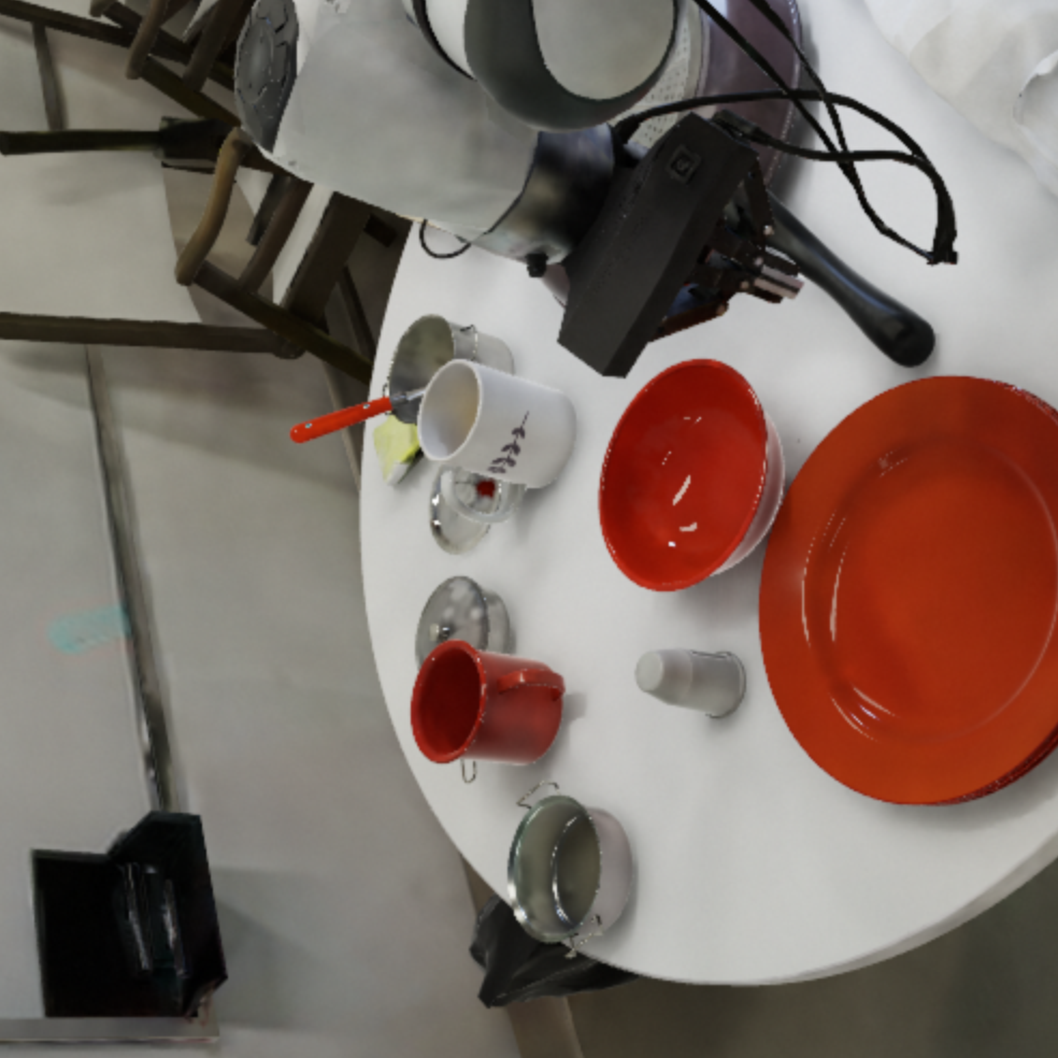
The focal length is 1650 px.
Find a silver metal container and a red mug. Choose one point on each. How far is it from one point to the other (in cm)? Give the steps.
Silver metal container: pixel (564, 837), depth ≈ 120.3 cm
Red mug: pixel (454, 719), depth ≈ 125.8 cm
Gap in the image plane ≈ 11.6 cm
Depth gap = 125.8 - 120.3 = 5.5 cm
Total distance = sqrt(gap in the image plane^2 + depth gap^2) = sqrt(11.6^2 + 5.5^2) = 12.8 cm
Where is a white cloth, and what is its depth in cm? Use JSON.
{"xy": [1044, 33], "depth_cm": 97.5}
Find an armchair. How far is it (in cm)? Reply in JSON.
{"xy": [91, 252], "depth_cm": 245.6}
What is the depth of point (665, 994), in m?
2.098
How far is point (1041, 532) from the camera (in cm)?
94.4
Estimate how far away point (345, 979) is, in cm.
202.4
